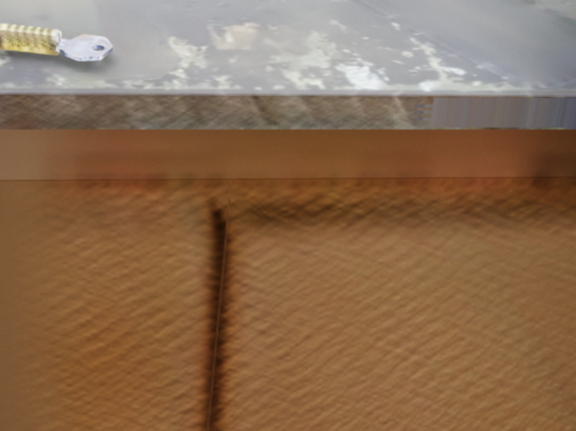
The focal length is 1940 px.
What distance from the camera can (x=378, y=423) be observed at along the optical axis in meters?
1.015

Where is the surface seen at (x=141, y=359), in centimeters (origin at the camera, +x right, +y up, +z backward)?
(-7.3, -7.1, -96.6)

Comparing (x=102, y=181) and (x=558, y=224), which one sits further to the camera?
(x=558, y=224)

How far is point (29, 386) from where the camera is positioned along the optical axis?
0.961m

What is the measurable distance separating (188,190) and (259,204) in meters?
0.036

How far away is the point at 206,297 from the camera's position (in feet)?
3.130

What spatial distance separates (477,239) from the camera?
38.03 inches

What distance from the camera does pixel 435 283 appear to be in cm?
97.5

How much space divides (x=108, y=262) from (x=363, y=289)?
13.0cm

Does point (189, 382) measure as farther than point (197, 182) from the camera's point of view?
Yes

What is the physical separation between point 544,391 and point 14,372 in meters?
0.279

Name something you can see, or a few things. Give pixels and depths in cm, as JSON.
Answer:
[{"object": "silver key", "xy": [50, 43], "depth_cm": 89.9}]

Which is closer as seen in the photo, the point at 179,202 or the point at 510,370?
the point at 179,202

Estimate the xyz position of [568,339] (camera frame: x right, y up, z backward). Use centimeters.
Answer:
(14.6, -6.5, -100.9)

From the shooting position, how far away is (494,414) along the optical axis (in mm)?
1026

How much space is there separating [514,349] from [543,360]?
19 millimetres

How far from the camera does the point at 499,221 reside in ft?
3.158

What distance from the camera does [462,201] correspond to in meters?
0.953
